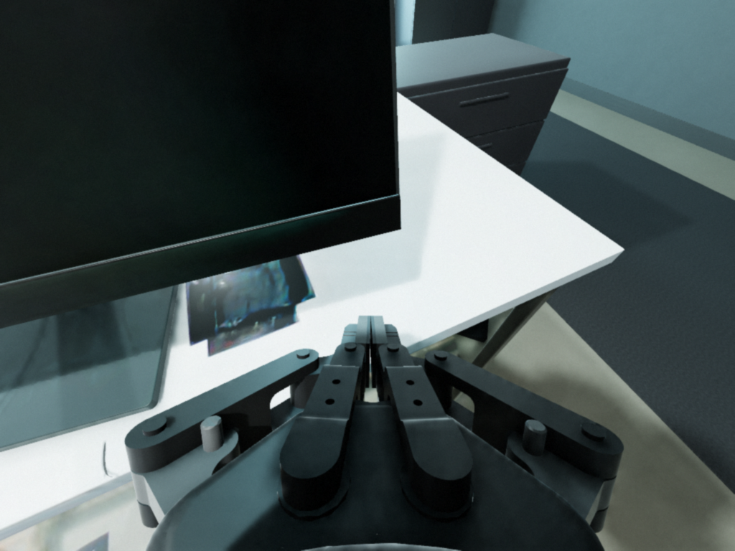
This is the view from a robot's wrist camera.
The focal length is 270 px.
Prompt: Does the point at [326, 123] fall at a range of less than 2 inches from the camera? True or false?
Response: False.

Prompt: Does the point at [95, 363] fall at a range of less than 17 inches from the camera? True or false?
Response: True.

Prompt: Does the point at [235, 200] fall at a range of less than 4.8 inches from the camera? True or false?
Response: False.

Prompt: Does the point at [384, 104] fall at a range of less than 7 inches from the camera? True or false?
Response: True.

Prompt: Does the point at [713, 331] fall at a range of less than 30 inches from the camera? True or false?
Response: False.

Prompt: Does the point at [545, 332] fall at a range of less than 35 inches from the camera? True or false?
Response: False.

